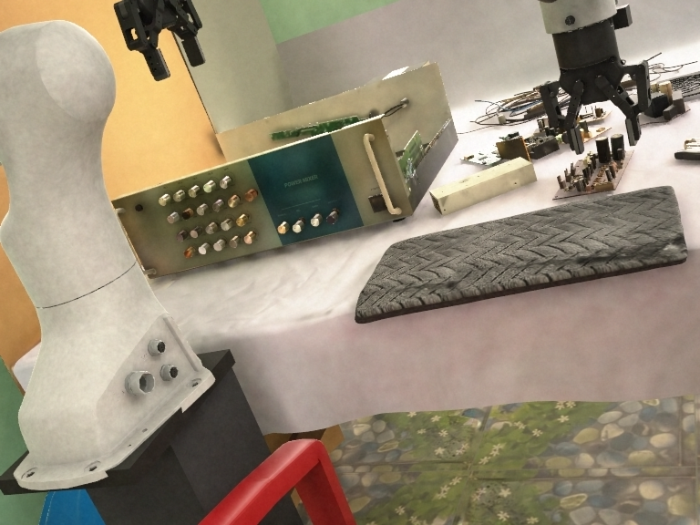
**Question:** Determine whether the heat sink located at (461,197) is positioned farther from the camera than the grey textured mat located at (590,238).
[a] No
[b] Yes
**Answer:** b

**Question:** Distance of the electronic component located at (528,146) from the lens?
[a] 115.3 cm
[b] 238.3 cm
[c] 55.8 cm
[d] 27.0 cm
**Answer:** a

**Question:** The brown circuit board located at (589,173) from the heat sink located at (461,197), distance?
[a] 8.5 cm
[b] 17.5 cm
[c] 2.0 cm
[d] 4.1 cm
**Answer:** b

